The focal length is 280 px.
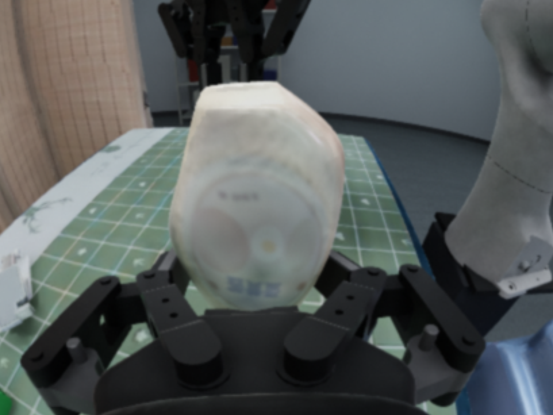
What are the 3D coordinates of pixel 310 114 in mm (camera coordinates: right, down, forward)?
(12, -32, 92)

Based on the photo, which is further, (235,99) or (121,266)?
(121,266)

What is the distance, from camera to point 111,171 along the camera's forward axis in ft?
1.664

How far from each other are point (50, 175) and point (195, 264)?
1025mm

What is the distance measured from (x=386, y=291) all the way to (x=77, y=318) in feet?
0.376

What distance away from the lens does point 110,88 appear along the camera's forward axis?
709 millimetres

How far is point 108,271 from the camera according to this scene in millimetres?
285

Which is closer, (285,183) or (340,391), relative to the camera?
(340,391)

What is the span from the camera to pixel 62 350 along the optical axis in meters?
0.054

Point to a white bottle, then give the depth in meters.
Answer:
[252,185], 0.092 meters

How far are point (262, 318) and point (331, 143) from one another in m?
0.062

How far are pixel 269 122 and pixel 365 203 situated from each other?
14.95 inches

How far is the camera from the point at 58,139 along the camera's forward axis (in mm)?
755

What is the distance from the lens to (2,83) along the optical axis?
0.413 meters

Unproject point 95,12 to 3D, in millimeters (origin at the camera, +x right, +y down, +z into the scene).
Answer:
(-520, -601, 555)

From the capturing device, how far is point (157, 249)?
0.324m

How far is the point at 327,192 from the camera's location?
0.098 metres

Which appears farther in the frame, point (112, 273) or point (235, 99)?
point (112, 273)
